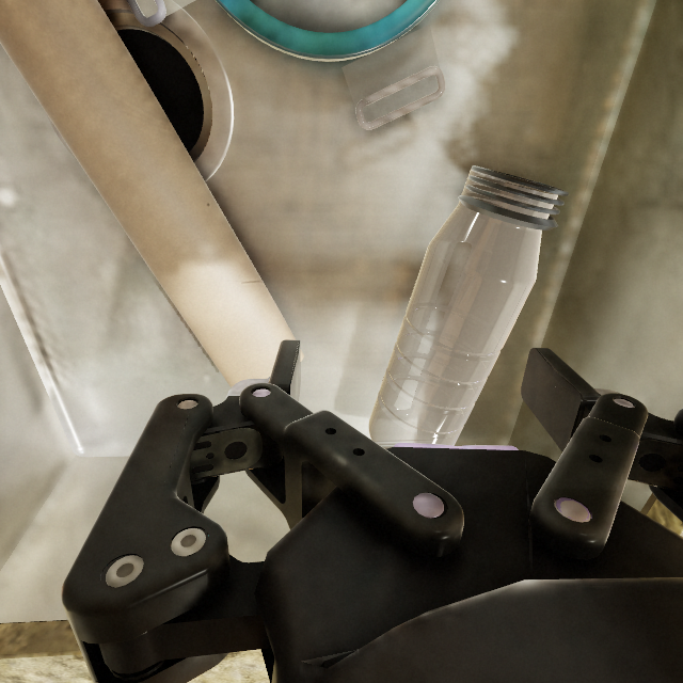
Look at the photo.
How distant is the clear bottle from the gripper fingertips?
about 0.084 m
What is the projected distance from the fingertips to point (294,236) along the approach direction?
about 0.126 m
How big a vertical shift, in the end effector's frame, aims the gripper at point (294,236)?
up: 0.026 m
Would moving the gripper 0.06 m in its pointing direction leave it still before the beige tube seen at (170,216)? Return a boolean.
true
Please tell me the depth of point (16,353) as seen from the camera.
about 0.286 m
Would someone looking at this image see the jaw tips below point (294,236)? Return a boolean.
true
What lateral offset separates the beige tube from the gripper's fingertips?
left: 0.123 m
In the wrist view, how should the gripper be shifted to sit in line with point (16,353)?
left: 0.254 m, then down: 0.050 m
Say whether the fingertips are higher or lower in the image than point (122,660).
higher
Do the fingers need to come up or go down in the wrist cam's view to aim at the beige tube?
up
